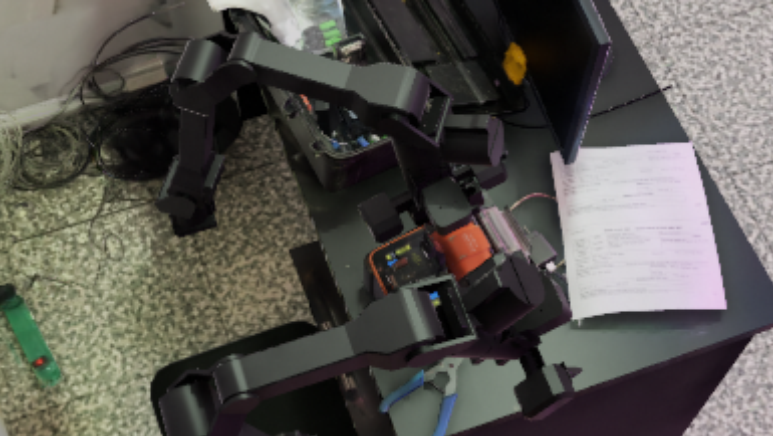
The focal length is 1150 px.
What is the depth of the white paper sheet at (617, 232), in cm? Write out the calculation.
Actual span ≈ 21.5 cm
Edges: (564, 240), (710, 220)
Span in the image = sqrt((710 - 564)^2 + (240 - 220)^2) = 147 px
Depth = focal length * actual span / span in the image = 1150 * 21.5 / 147 = 168.2 cm
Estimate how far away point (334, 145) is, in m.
1.755
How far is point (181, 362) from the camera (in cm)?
196.8
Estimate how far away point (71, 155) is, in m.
2.626
